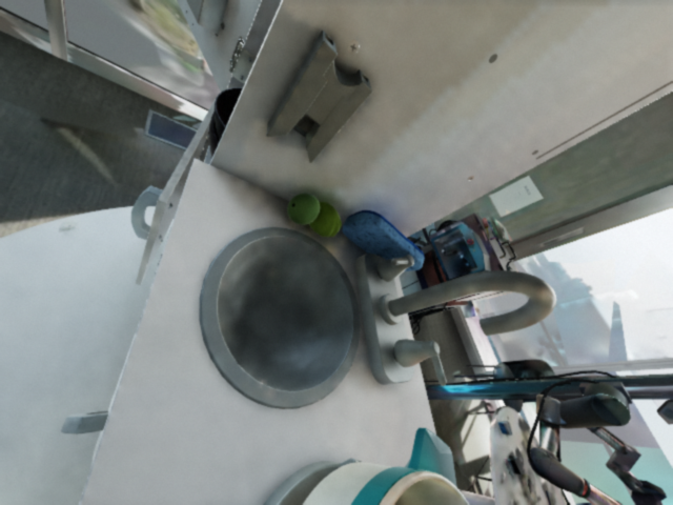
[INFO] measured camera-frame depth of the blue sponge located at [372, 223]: 26.6 cm.
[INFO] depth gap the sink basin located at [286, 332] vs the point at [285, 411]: 9.3 cm.
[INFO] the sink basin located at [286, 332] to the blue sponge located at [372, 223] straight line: 16.2 cm.
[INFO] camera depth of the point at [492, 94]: 18.5 cm.
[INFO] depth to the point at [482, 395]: 140.0 cm.
